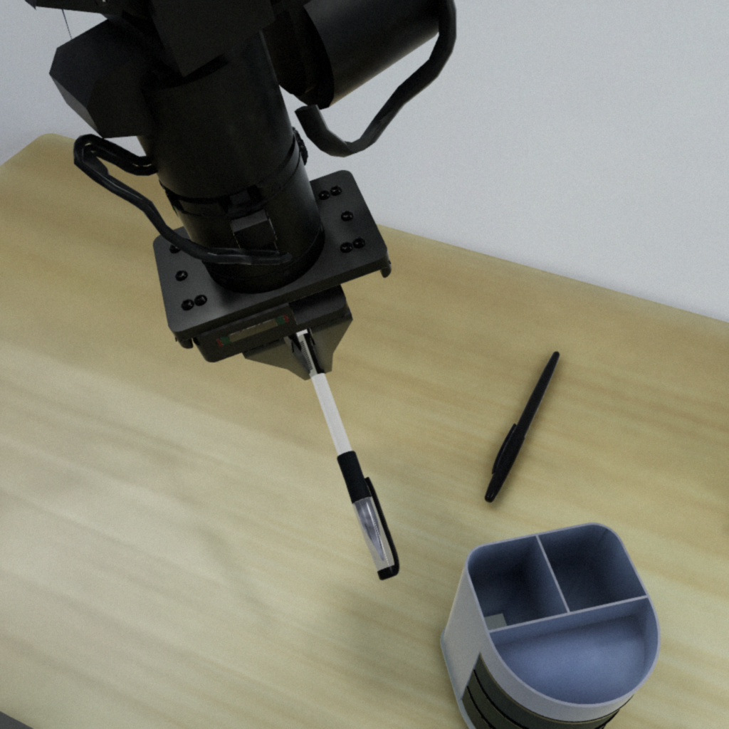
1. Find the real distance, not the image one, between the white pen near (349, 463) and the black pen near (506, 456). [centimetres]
15.9 cm
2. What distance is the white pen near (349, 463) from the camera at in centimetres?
38.2 cm
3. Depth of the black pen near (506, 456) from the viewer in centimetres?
50.1 cm
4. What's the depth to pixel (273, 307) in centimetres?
32.2 cm
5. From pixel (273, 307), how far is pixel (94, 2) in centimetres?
14.9 cm
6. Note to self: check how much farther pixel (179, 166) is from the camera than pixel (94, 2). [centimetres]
7.0 cm
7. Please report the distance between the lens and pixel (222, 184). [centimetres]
27.0 cm
